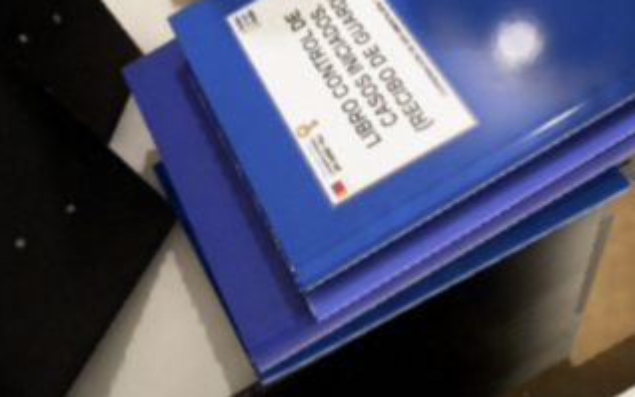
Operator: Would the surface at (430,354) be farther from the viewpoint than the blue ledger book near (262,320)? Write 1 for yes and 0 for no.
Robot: 1
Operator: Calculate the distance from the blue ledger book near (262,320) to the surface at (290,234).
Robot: 58mm.
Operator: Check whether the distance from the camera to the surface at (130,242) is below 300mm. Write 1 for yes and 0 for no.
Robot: 0
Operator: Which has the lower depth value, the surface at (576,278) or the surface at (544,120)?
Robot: The surface at (544,120).
